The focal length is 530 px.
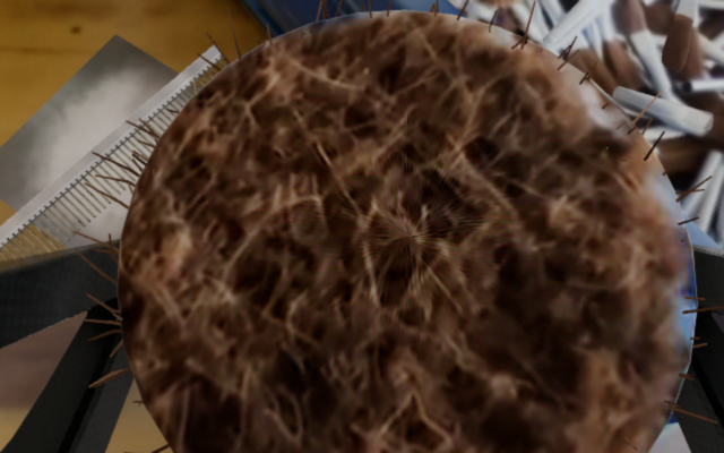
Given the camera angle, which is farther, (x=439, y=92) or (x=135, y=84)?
(x=135, y=84)

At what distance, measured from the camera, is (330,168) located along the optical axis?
0.081 metres

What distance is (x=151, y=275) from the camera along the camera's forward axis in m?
0.076

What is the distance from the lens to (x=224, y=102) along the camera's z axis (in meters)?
0.086

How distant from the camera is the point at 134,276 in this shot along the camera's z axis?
77 millimetres

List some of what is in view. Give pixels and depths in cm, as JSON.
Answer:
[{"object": "silver metal comb", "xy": [104, 144], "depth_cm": 26.3}]

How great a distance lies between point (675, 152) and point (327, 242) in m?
0.166

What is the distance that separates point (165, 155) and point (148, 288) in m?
0.021

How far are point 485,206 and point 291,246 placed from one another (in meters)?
0.029

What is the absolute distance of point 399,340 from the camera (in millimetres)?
73

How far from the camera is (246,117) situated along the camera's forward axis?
0.084 metres

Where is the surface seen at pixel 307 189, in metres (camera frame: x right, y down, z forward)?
(-0.008, -0.005, 0.080)

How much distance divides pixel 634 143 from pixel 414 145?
3.5cm

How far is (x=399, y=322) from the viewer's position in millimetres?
73

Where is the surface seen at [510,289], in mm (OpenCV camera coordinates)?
(21, 9, 75)

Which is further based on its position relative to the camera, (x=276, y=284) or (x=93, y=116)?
(x=93, y=116)

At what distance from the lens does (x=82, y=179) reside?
263mm
